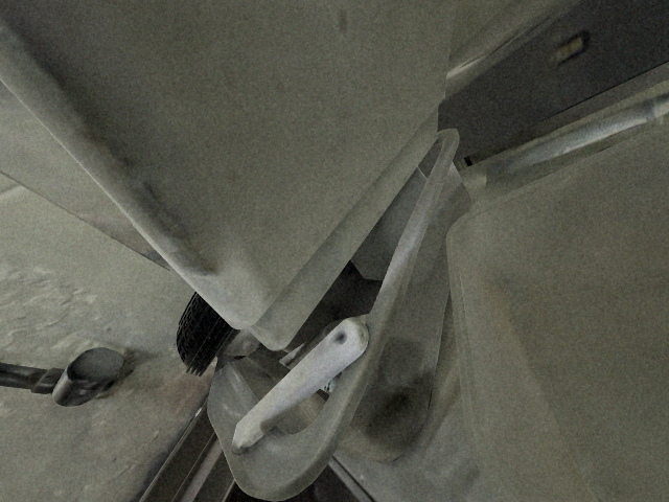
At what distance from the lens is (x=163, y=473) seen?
0.278 metres

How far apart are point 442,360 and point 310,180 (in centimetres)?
17.8

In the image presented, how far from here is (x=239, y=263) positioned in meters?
0.085

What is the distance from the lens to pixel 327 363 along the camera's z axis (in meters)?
0.108

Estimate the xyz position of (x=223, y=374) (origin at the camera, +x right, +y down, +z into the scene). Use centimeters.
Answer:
(-12.0, 13.3, 21.0)

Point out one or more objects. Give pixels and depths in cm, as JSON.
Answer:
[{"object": "white handled utensil", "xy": [287, 395], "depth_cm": 11.1}, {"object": "tap knob", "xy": [83, 382], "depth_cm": 19.6}]

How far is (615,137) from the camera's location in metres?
0.182

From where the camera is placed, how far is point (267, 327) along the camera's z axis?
119 millimetres

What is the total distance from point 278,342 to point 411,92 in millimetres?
211

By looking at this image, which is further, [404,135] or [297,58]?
[404,135]

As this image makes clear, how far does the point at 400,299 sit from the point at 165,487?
1.437 feet

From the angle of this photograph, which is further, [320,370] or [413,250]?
[413,250]

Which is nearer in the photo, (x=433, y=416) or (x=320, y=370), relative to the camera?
(x=320, y=370)

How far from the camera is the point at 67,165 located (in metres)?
0.148

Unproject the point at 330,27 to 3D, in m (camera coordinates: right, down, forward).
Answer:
(-0.002, -0.093, 0.082)

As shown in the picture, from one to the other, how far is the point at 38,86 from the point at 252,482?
16.5 centimetres

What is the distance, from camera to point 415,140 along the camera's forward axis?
0.200m

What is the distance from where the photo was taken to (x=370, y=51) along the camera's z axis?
4.11 inches
